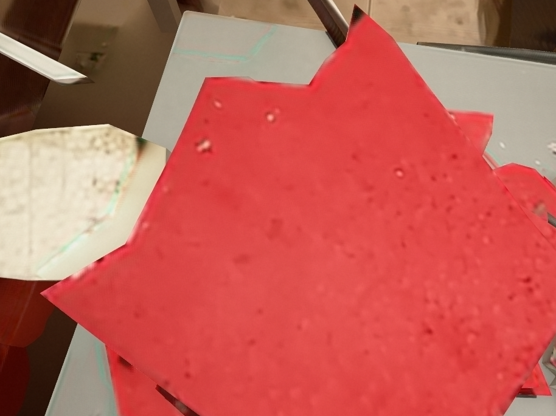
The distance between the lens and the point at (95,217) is 23.1 centimeters.
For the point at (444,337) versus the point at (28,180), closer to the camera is the point at (444,337).
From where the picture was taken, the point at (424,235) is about 18.8 centimeters away.
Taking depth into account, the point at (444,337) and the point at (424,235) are 4.8 centimeters apart.
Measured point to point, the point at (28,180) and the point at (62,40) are 20.0 centimeters apart.
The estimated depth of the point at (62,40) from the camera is 36.5 centimeters.
